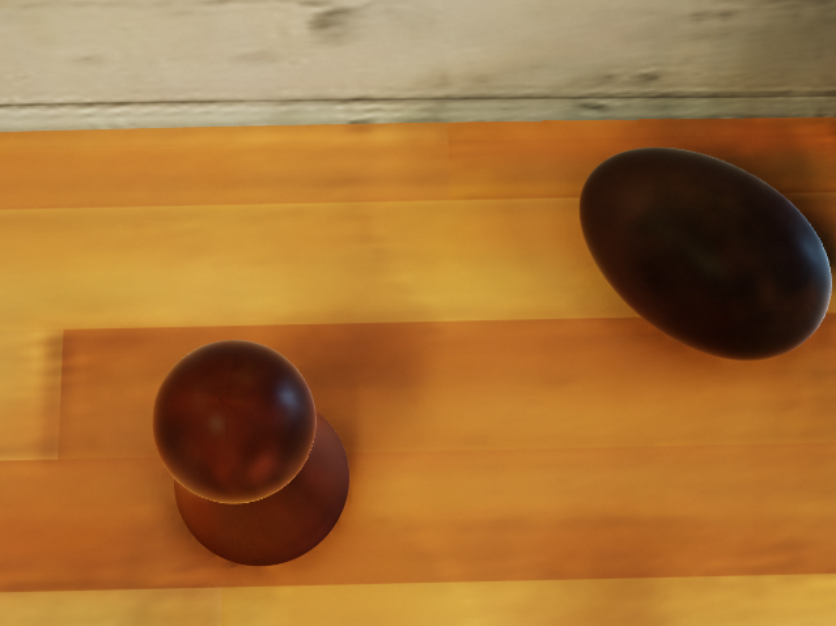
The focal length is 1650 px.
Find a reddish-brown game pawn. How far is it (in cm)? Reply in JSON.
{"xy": [238, 422], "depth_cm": 29.6}
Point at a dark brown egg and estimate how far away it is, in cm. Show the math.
Position in the image: (720, 248)
Edges: (581, 191), (825, 313)
Apparent size = sqrt((825 - 581)**2 + (313 - 191)**2) = 273 px
True size ~ 5.8 cm
Distance = focal length * true size / apparent size = 1650 * 5.8 / 273 = 35.1 cm
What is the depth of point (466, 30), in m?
0.346
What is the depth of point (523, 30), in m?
0.347
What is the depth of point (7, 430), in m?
0.370
